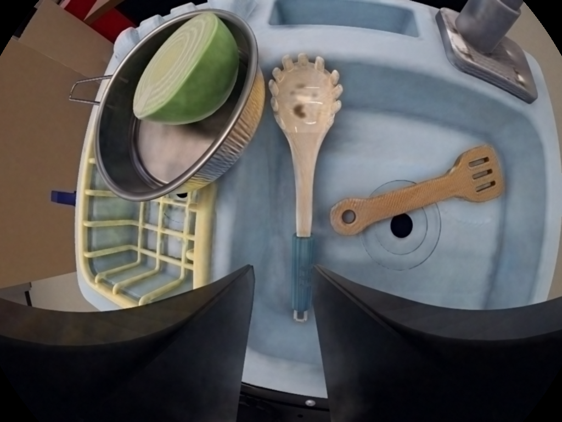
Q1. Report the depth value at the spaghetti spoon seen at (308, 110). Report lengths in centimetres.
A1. 11.7

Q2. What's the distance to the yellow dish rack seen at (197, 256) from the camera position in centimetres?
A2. 10.3

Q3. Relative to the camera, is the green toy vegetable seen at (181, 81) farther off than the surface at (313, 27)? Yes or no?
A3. No

